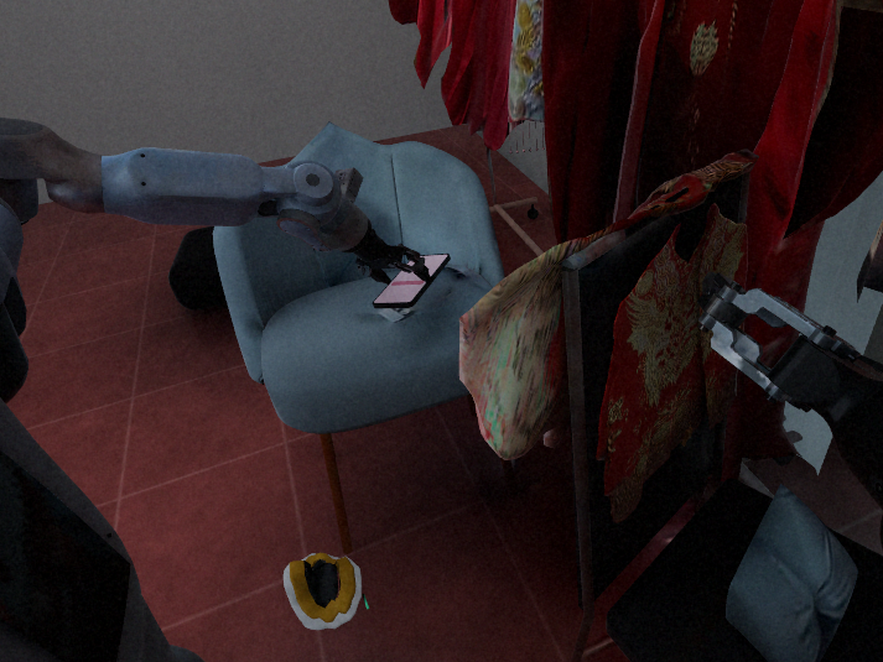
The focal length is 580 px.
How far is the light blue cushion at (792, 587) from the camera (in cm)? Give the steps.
Real span ≈ 16.6 cm
Edges: (760, 653), (824, 524)
Span in pixels = √((824 - 760)² + (653 - 524)²) = 144 px
Distance = focal length × real span / span in pixels = 580 × 16.6 / 144 = 66.9 cm
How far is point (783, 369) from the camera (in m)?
0.26
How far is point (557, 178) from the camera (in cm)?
101.9
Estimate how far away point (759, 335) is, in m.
0.74
